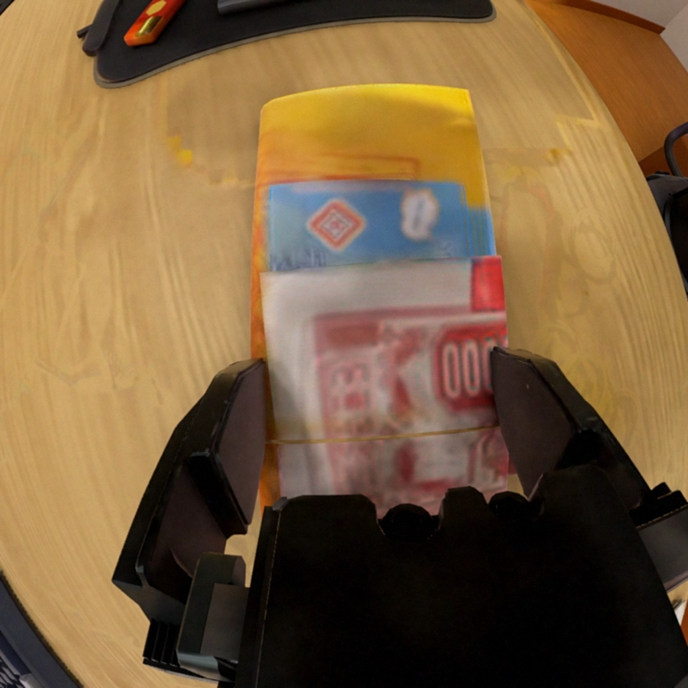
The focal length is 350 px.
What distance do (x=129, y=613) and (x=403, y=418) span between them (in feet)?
0.59

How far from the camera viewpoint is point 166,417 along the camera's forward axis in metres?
0.13

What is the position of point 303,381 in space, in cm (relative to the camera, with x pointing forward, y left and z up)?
(9.9, 1.1, -1.1)

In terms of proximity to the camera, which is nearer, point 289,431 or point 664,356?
point 289,431

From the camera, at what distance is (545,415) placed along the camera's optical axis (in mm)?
69

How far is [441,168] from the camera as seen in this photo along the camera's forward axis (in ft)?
0.33

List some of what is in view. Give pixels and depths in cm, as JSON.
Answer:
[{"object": "red lighter", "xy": [147, 25], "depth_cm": 12.0}, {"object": "office chair", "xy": [672, 163], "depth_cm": 45.8}]

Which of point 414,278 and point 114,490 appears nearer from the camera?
point 414,278

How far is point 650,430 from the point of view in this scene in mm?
133

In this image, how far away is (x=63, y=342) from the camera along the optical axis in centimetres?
12.8

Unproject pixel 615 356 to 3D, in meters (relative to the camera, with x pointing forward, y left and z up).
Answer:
(0.134, -0.130, -0.006)

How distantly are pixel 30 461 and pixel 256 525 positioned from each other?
0.423 feet

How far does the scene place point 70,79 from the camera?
0.436 ft

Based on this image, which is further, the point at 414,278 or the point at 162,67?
the point at 162,67

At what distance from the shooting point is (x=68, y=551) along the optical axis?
0.12 m

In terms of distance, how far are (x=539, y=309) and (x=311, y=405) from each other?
0.10 meters

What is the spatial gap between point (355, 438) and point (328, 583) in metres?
0.08

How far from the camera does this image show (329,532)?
0.03 meters
